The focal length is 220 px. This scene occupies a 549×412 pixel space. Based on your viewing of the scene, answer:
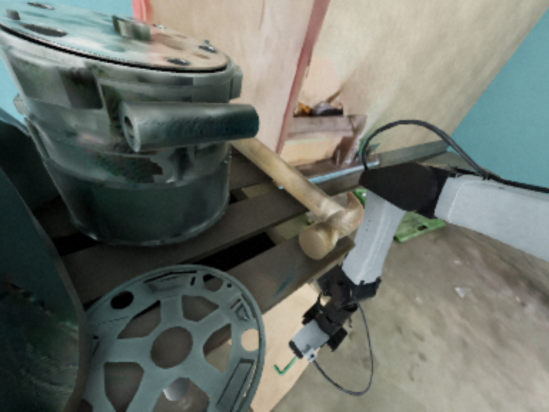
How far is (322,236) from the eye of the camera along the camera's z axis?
6.66 inches

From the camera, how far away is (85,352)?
11.1 centimetres

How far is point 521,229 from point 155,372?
11.76 inches

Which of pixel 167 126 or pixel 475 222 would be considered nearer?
pixel 167 126

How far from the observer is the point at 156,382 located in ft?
0.37

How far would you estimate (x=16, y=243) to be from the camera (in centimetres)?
11.2

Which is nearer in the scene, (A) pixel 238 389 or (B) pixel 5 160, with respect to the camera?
(A) pixel 238 389

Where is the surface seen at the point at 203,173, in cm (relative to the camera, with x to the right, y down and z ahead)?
(-4.3, -2.1, 15.3)

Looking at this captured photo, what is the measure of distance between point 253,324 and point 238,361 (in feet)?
0.07

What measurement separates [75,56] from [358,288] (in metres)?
0.44

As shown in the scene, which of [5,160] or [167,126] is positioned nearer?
[167,126]

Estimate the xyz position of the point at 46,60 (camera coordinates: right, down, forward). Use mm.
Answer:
(-81, -53, 92)

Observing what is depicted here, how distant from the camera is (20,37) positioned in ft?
0.32

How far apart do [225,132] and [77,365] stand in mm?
120

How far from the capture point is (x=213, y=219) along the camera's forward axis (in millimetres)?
188

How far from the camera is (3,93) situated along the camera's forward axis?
1.692 ft

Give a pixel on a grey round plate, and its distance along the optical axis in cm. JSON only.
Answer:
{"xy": [228, 399], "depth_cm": 11.2}

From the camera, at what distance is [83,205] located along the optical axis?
0.469ft
